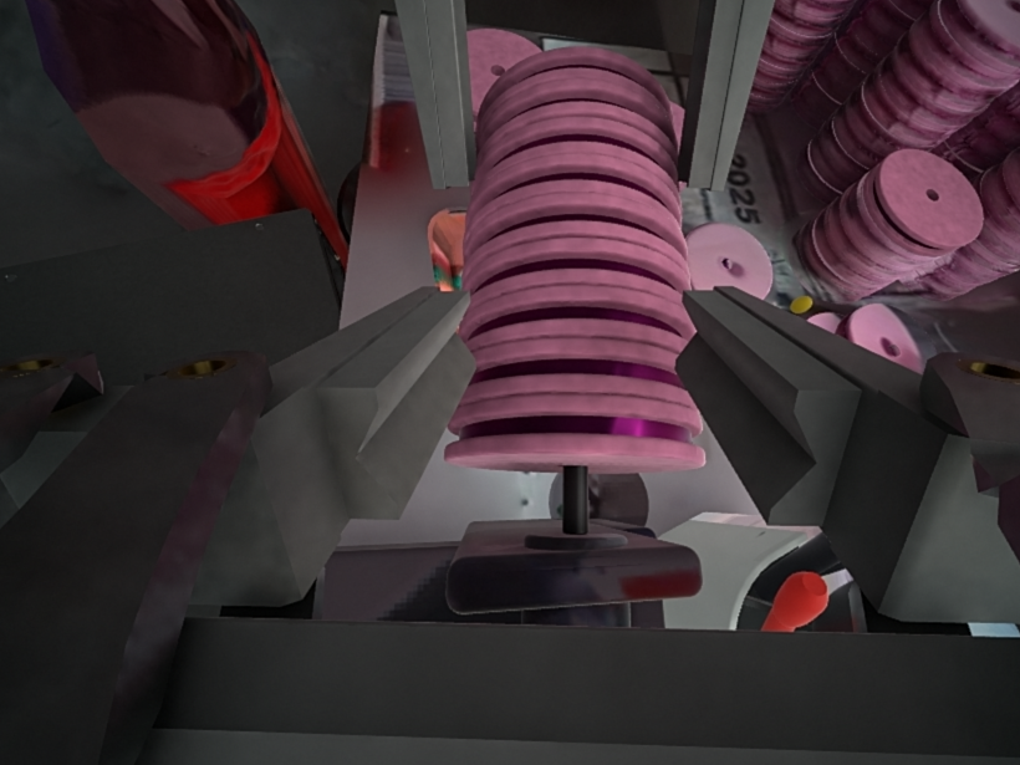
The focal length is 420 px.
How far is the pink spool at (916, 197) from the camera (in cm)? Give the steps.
Physical size ≈ 8.5 cm
Opposite edges: (880, 161), (963, 244)
Size in pixels = √((963 - 880)² + (244 - 161)²) = 117 px
Distance from the camera = focal length × physical size / size in pixels = 420 × 8.5 / 117 = 30.5 cm
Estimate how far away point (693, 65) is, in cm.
14.5
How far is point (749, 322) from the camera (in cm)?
7.7
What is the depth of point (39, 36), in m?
0.45
